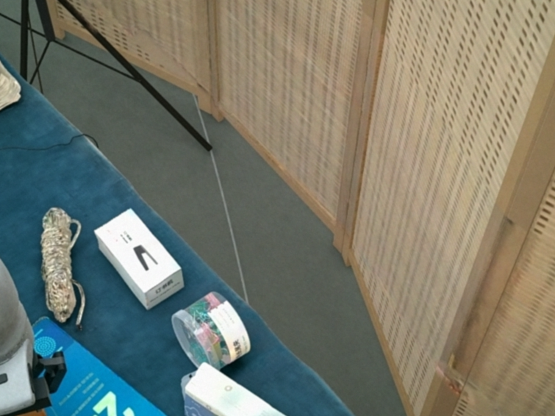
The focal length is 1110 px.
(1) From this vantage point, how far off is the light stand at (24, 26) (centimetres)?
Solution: 236 cm
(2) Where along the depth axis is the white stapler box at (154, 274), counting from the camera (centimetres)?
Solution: 153 cm
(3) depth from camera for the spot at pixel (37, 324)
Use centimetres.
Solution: 154 cm
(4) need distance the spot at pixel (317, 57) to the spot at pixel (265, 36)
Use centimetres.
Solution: 18 cm
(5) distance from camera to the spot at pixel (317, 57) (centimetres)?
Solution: 208 cm
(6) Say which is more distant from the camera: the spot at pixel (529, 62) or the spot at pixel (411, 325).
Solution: the spot at pixel (411, 325)
